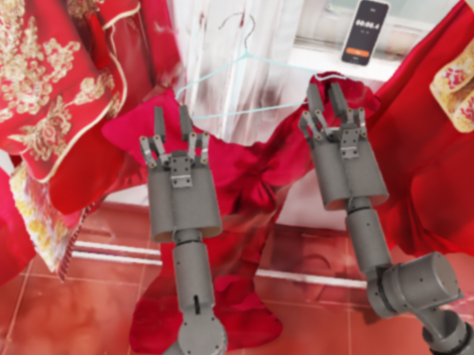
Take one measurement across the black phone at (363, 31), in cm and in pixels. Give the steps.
True span ≈ 8.3 cm
Endpoints: (349, 26), (380, 37)
Apparent span = √((380 − 349)² + (37 − 26)²) = 33 px
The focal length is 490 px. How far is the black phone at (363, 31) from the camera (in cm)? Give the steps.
Depth = focal length × true span ÷ apparent span = 490 × 8.3 ÷ 33 = 123.2 cm
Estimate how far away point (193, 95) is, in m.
0.874
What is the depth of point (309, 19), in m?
1.196
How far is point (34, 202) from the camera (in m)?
0.862
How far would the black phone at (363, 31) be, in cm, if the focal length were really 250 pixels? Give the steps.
Depth = focal length × true span ÷ apparent span = 250 × 8.3 ÷ 33 = 62.9 cm
